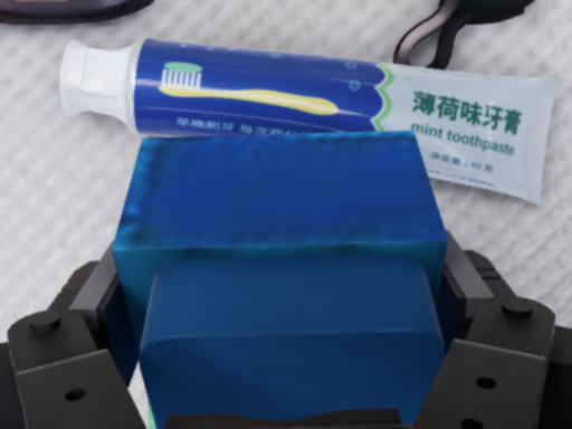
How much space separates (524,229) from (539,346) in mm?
189

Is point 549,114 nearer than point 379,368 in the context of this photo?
No

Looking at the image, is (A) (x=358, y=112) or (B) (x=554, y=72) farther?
(B) (x=554, y=72)

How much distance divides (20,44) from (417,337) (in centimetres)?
23.8

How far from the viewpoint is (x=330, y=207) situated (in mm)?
127

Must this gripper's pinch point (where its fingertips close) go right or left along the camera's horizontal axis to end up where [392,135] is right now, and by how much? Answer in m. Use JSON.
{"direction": "right", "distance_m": 0.025}

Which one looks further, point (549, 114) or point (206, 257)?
point (549, 114)

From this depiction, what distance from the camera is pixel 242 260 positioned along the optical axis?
0.121 metres

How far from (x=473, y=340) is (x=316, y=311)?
0.026 m

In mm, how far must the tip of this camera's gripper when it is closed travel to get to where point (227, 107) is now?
108

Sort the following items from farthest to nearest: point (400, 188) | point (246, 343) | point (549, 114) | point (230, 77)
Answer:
point (549, 114) > point (230, 77) > point (400, 188) > point (246, 343)

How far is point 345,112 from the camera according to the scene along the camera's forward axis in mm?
243

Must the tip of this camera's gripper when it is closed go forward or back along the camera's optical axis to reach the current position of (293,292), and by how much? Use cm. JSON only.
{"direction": "back", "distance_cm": 3.7}

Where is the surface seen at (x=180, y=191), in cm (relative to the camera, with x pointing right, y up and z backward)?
(-2.2, 0.5, -13.2)

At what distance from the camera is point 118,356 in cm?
12.3

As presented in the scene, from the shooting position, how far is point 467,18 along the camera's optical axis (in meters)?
0.268

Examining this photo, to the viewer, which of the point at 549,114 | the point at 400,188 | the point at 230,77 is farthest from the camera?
the point at 549,114

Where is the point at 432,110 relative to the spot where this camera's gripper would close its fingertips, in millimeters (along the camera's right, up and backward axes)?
(57, 54, -93)

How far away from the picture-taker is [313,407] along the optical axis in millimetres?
121

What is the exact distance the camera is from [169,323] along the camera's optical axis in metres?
0.110

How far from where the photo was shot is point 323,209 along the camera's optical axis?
0.127 meters

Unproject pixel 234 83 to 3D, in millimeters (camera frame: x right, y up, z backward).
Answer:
(-19, 49, -241)

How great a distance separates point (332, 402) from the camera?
0.120m

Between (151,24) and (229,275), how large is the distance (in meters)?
0.192

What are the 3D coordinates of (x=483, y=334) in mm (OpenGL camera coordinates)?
(31, -19, -101)

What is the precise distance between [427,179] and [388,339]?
4.0 centimetres

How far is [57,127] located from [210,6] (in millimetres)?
84
